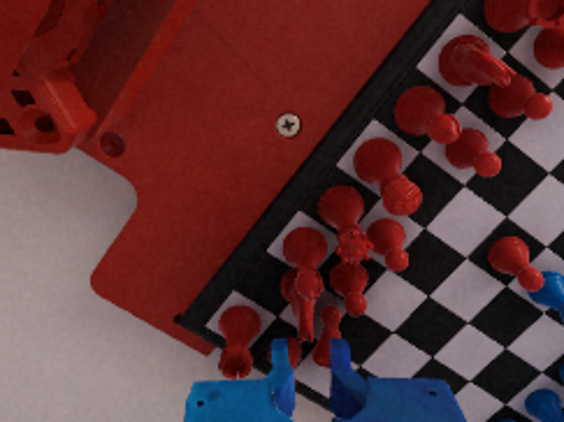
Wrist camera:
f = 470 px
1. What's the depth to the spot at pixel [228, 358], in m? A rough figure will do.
0.18 meters
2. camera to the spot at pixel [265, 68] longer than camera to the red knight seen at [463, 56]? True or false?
true
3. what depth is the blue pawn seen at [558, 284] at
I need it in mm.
184 millimeters
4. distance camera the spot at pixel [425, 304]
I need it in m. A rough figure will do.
0.20 meters
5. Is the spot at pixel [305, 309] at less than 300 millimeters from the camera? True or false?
true
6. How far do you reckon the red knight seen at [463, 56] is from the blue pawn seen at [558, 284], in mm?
100 millimeters
